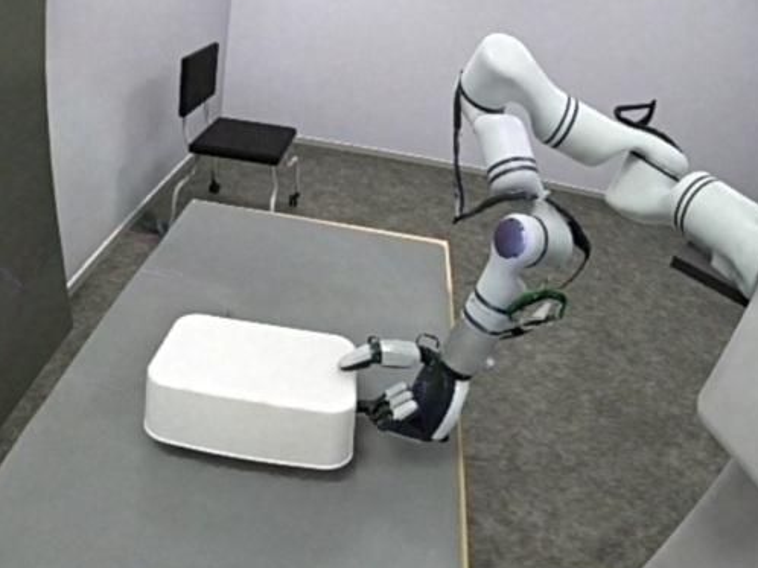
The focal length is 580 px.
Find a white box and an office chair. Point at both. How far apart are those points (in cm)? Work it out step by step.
White box: pixel (222, 398), depth ≈ 63.8 cm
Office chair: pixel (262, 145), depth ≈ 250.6 cm
Offset across the image ≈ 70.1 cm
Depth offset = 250.6 - 63.8 = 186.8 cm
Straight-line distance = √(offset across the image² + depth offset²) = √(70.1² + 186.8²) = 199.5 cm
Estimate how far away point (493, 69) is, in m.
0.625
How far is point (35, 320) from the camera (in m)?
1.641
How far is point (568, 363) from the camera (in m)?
2.259
